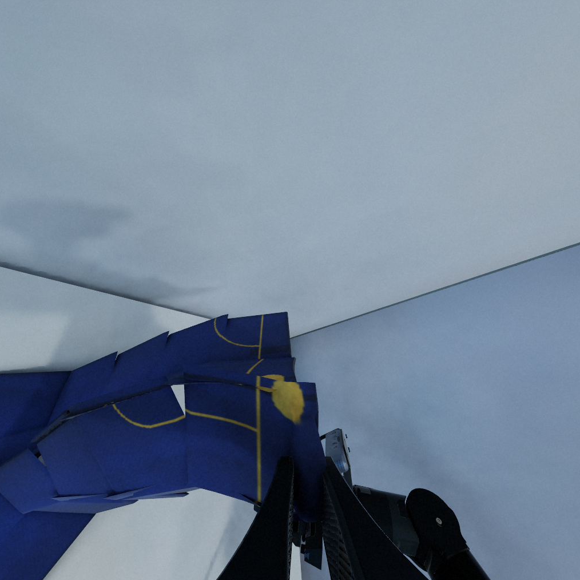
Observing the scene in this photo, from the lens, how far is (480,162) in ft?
0.78

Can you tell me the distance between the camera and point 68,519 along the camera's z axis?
23.9 cm

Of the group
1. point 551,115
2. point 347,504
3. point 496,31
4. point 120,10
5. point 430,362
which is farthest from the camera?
point 430,362

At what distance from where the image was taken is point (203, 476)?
0.14m

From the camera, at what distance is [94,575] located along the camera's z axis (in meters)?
0.26

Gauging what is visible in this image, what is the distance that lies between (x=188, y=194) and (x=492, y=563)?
2.240 ft

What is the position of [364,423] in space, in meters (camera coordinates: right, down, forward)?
(0.173, 0.314, 0.513)

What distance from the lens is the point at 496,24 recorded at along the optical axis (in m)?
0.15

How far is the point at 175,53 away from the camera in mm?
149

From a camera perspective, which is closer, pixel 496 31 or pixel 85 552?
pixel 496 31

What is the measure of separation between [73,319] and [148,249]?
16.8cm

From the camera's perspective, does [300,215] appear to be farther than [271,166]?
Yes

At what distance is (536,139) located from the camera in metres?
0.22

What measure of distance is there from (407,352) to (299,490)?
497 millimetres

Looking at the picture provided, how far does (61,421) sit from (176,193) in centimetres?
22.8

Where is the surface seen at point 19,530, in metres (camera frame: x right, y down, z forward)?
(-0.274, 0.243, 0.218)

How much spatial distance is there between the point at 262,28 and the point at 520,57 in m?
0.19

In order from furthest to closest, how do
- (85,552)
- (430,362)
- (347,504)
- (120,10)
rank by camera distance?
1. (430,362)
2. (85,552)
3. (120,10)
4. (347,504)

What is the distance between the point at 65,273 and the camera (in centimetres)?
34.3

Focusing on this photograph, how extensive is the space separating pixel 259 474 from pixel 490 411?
475 mm

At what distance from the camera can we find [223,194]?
246 millimetres

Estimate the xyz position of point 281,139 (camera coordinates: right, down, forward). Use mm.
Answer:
(-9, -139, 202)

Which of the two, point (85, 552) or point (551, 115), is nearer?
point (551, 115)
